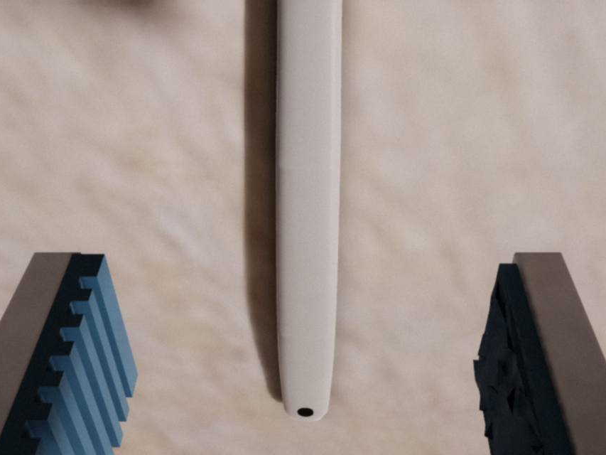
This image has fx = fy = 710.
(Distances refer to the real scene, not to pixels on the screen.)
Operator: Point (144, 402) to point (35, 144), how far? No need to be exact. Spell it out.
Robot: three inches
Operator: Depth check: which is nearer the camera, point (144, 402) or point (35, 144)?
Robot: point (35, 144)
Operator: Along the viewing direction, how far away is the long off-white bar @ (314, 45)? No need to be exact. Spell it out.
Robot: five inches
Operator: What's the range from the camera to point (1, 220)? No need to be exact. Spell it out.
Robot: six inches
